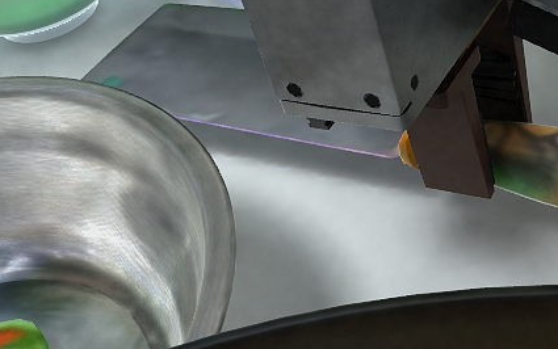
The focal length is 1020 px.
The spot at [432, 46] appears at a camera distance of 294 mm.
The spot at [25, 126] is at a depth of 385 mm.
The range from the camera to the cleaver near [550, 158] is 356 mm.
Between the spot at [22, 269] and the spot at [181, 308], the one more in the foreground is the spot at [181, 308].
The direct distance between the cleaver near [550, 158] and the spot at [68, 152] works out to 175 mm.
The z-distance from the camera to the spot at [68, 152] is 382 mm.
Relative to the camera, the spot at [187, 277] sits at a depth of 341 mm.
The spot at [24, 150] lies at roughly 389 mm from the camera.
